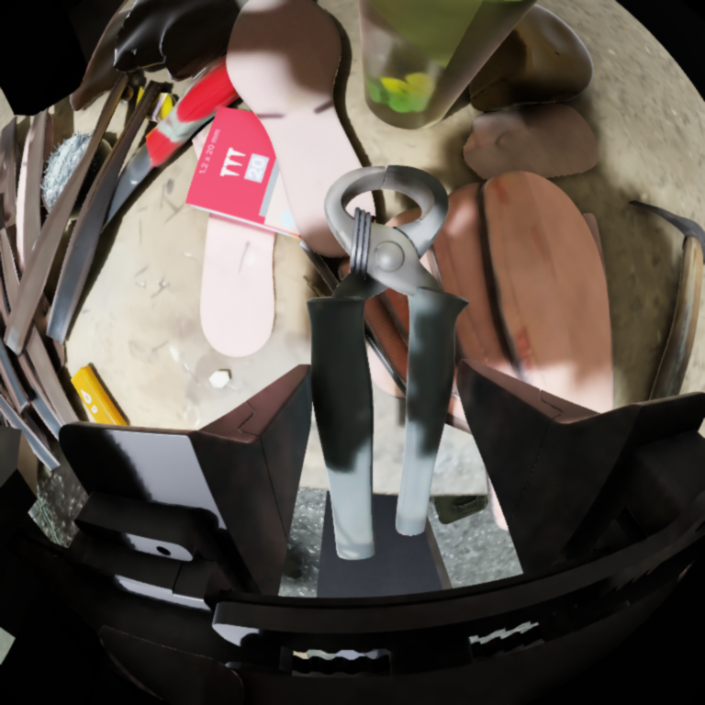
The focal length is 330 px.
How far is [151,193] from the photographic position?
0.184 m

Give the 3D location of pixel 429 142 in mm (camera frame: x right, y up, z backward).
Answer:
(49, 135, -182)

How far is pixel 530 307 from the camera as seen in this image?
16.0 centimetres

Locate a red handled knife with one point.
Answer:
[195, 115]

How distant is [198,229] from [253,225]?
0.039 metres

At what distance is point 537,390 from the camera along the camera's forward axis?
78mm

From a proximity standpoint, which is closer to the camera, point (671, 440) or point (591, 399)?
point (671, 440)

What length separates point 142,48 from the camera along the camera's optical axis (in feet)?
0.417

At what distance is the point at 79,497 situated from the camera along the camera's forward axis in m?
0.425

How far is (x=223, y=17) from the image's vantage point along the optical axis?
144 mm

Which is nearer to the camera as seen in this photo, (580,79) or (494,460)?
(494,460)

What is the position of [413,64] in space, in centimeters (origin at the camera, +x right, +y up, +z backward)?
(2.7, 12.5, -10.6)

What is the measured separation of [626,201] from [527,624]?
1679 millimetres

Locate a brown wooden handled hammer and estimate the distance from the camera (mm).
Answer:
(672,378), 190 mm

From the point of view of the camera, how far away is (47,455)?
0.197 m

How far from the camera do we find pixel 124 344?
20.1 centimetres

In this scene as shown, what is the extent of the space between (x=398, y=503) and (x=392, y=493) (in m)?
0.110

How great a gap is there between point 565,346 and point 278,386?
16.6 cm

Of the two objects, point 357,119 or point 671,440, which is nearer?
point 671,440
